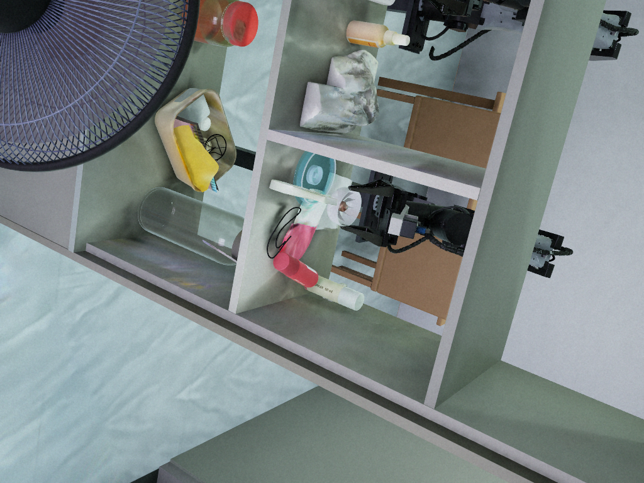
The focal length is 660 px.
[INFO] straight-line distance the clear bottle at (202, 219) to the beige basket at (163, 127) (metres): 0.2
[INFO] the beige basket at (163, 127) depth value (metres): 1.3
[INFO] far object the point at (224, 81) vs the crumpled cloth at (353, 75): point at (224, 81)
[INFO] the point at (255, 97) camera range (metres): 3.0
